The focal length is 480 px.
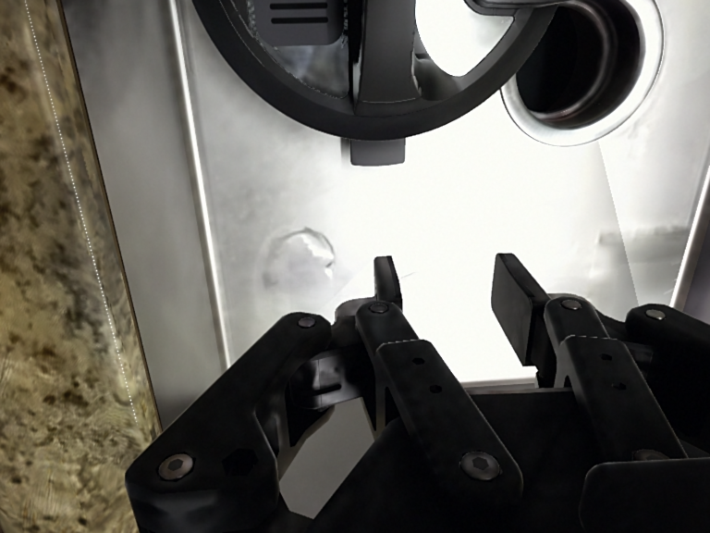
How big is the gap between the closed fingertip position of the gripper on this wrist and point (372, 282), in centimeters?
22.2

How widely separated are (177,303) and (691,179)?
1.258ft

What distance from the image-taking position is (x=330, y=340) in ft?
0.39

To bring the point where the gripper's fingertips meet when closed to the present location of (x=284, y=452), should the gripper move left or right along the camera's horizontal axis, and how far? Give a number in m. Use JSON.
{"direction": "left", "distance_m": 0.046}

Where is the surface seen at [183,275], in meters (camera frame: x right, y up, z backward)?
(-0.112, -0.006, -0.314)

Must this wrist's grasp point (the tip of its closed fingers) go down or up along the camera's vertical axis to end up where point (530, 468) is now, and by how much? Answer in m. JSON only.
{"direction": "down", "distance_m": 0.028}

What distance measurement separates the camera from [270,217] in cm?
36.2

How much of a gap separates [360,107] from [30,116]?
6.39 inches

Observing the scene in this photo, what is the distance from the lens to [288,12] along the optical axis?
26.4 centimetres

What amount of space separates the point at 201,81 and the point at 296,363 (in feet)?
0.89

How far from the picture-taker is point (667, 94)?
345 mm

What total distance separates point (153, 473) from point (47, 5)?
0.18 meters

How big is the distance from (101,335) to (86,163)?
0.08 metres

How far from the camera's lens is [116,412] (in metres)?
0.23

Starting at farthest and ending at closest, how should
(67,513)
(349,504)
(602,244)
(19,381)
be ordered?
(602,244), (67,513), (19,381), (349,504)

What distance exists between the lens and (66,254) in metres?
0.20

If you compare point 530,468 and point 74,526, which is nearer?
point 530,468

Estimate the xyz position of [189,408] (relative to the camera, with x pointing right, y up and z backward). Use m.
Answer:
(-0.031, -0.026, -0.090)

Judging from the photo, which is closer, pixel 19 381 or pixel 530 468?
pixel 530 468

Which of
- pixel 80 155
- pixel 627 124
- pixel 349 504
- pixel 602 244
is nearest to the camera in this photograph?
pixel 349 504

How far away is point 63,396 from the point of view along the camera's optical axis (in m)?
0.23

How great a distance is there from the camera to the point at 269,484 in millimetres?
76

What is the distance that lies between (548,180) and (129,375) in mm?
312

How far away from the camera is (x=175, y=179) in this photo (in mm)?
305

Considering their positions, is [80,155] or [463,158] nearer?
[80,155]

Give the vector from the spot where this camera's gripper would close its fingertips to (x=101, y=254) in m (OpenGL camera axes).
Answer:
(-0.139, 0.009, -0.036)

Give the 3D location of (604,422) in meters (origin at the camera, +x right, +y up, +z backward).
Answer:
(0.040, -0.025, -0.078)
